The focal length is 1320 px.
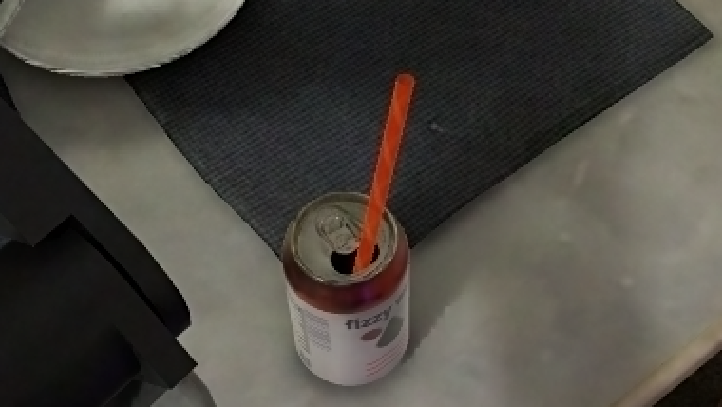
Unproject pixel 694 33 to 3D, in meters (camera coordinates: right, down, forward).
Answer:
(0.224, -0.115, 0.874)

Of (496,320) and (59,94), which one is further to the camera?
(59,94)

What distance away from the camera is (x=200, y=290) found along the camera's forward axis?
792mm

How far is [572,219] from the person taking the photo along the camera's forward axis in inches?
31.84

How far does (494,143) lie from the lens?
835mm

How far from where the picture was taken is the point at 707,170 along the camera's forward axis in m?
0.824

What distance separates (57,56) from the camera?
864 mm

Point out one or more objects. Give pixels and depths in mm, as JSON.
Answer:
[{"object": "red straw", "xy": [371, 229], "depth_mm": 654}, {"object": "drink can", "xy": [339, 314], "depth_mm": 669}]

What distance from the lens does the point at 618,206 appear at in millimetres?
813

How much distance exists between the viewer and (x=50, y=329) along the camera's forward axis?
0.419 metres

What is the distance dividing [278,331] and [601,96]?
262 millimetres

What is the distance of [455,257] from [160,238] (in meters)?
0.179

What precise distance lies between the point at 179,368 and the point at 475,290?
0.372 m

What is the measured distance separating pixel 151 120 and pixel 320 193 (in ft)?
0.405

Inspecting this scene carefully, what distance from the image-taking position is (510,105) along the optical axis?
0.851 metres

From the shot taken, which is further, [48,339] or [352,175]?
[352,175]

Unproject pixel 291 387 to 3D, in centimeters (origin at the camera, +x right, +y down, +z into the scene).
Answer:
(-3.9, 10.5, 75.8)
